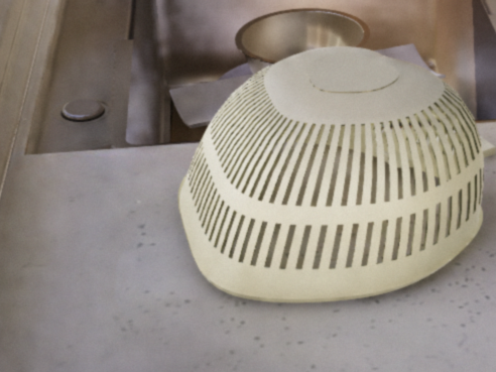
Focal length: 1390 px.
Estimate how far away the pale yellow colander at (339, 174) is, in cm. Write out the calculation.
Physical size ~ 21.6 cm
Endpoints: (186, 174), (483, 174)
Size in pixels = 483 - 186 = 297 px
Distance = focal length * physical size / size in pixels = 1390 * 21.6 / 297 = 101.1 cm
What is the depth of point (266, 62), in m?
1.522
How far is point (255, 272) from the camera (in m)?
0.942
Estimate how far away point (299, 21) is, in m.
1.641
